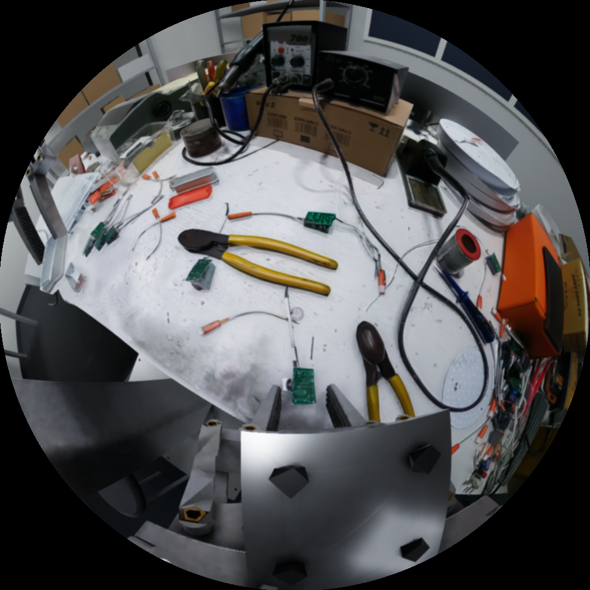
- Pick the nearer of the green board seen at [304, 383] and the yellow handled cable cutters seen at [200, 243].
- The green board.
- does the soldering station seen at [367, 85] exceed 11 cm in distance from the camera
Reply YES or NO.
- YES.
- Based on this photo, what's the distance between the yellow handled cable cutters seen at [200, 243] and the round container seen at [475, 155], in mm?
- Around 480 mm.
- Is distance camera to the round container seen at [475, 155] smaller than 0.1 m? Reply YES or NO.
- NO.
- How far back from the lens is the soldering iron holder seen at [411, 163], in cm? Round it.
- Around 24 cm.
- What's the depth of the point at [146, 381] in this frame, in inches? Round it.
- Around 15 in.
